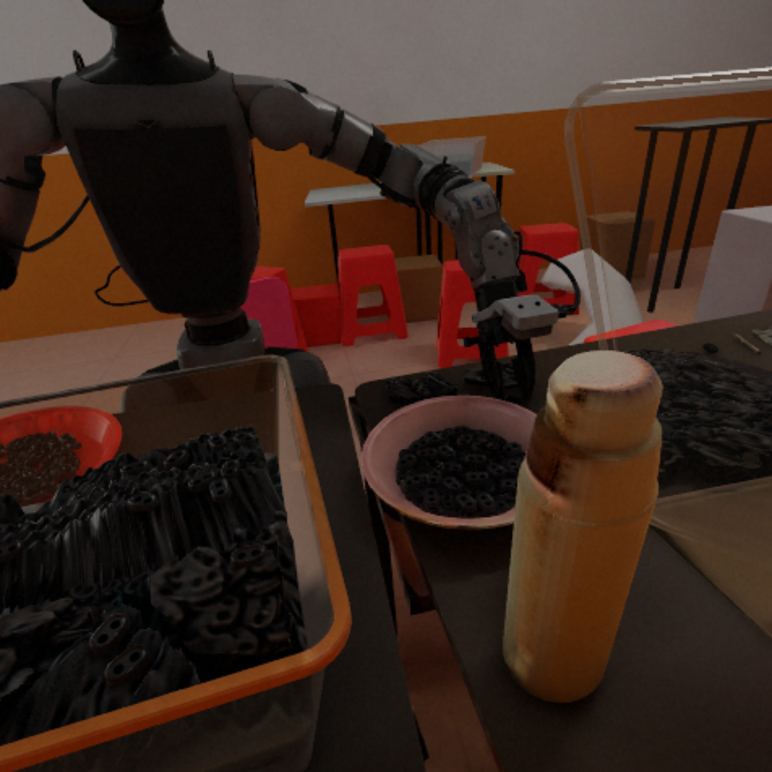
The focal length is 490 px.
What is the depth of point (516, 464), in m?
0.470
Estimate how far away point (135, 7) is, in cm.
49.1
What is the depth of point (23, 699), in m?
0.244
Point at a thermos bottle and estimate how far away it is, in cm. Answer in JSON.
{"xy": [579, 600], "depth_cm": 24.5}
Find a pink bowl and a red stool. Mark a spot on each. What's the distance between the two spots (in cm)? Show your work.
Pink bowl: pixel (451, 416), depth ≈ 54.6 cm
Red stool: pixel (381, 260), depth ≈ 234.9 cm
Gap across the image ≈ 65.4 cm
Depth gap = 234.9 - 54.6 = 180.3 cm
Total distance = √(gap across the image² + depth gap²) = √(65.4² + 180.3²) = 191.8 cm
